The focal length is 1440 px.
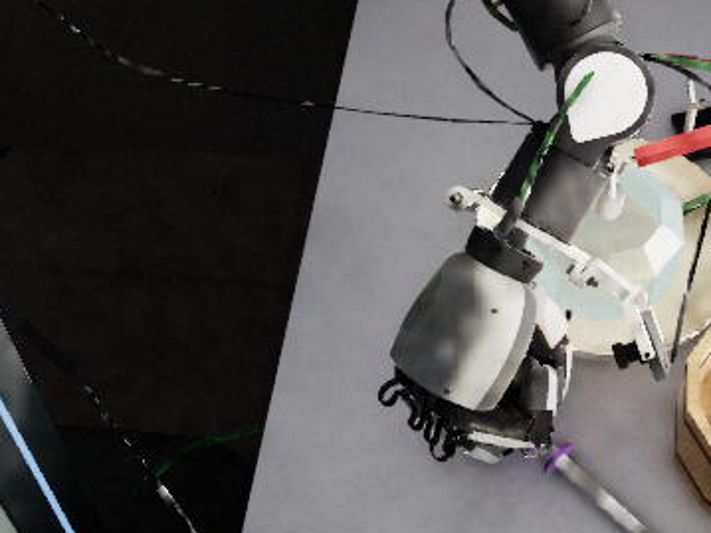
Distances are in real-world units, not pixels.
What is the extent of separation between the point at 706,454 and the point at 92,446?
0.859m

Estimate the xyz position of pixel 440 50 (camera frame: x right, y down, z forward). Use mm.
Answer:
(71, -180, 1215)

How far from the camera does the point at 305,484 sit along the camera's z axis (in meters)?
0.993

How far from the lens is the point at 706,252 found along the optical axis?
1.077 meters

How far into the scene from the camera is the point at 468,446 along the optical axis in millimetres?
965

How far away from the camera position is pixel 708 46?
1198 mm

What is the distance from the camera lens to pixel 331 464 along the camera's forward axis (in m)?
1.001

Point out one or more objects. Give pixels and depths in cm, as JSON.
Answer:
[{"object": "purple-handled rod", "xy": [579, 478], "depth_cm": 96.5}]

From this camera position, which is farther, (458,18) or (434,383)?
(458,18)

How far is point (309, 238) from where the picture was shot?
111.3 centimetres

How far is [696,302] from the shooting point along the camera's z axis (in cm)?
105.3

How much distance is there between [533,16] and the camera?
864 millimetres

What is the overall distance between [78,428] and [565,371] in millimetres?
796

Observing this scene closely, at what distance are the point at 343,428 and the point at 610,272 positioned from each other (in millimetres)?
240

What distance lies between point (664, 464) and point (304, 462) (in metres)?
0.248

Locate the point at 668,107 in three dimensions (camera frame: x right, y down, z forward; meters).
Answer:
(0.250, -0.127, 1.164)

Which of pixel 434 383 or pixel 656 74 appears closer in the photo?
pixel 434 383
